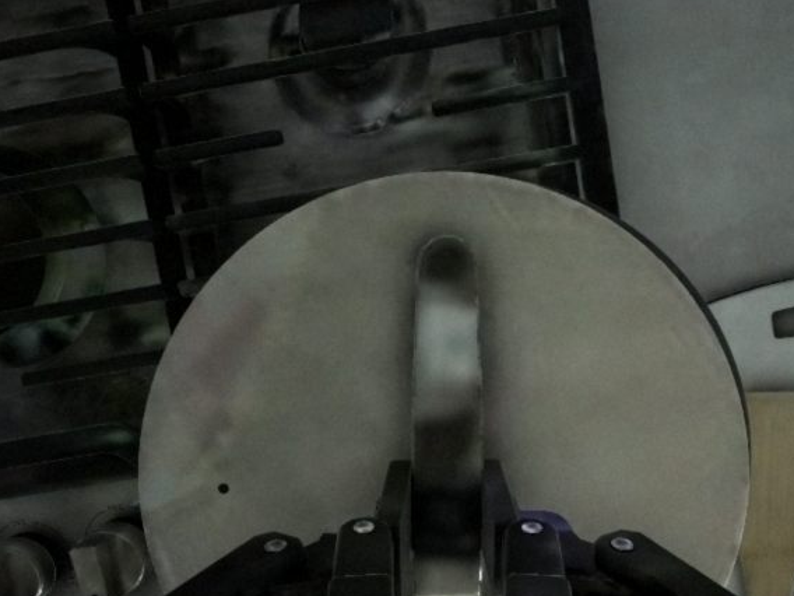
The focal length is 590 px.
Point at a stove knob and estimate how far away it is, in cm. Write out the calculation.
Location: (106, 577)
Edge pixels: (99, 524), (122, 595)
Apparent size = sqrt((122 - 99)^2 + (595 - 524)^2) = 75 px
True size ≈ 4.3 cm
Distance from the camera = focal length * true size / apparent size = 590 * 4.3 / 75 = 33.8 cm
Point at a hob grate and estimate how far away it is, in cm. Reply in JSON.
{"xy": [575, 38], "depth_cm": 30.6}
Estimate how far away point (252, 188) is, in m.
0.376
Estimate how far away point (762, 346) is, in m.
0.352
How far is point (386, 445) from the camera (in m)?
0.191
